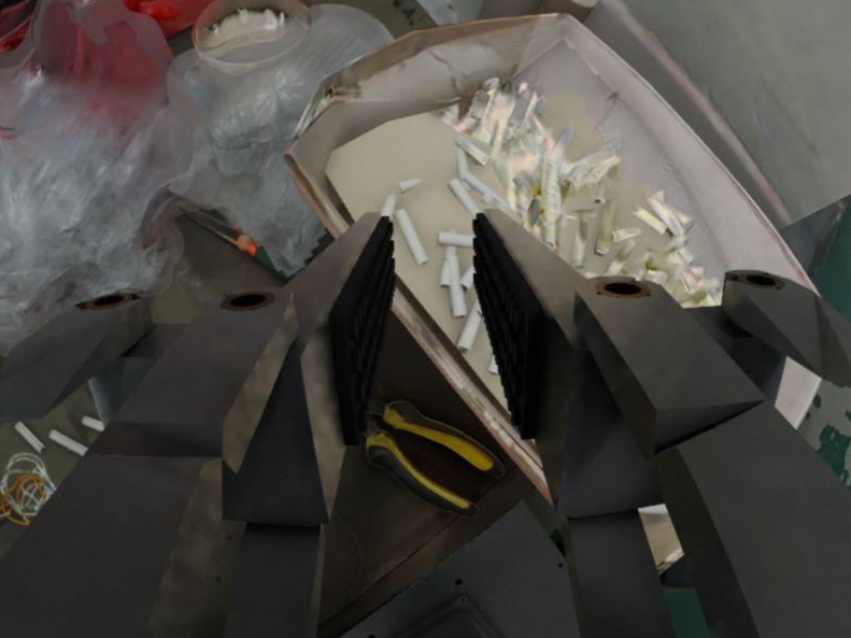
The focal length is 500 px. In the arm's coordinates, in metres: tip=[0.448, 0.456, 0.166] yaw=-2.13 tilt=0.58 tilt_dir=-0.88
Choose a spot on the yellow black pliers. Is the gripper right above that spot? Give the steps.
Yellow black pliers: pixel (399, 411)
Going straight down, the gripper lands at: (400, 305)
Error right in the picture ≈ 0.021 m
Error up in the picture ≈ -0.045 m
Picture right, in the arm's axes = (cos(yaw), sin(yaw)) = (cos(-2.13), sin(-2.13)) = (-0.531, -0.848)
Picture up, in the arm's axes = (-sin(yaw), cos(yaw)) = (0.848, -0.531)
Move = error right × picture right + error up × picture up = 0.021 × (-0.531, -0.848) + (-0.045) × (0.848, -0.531) = (-0.049, 0.006) m
Goal = tip + move = (0.448, 0.456) + (-0.049, 0.006) = (0.399, 0.462) m
Distance to move = √((-0.049)² + 0.006²) = 0.049 m
Lined up (within 0.02 m)? 0.049 ≥ 0.02, so no
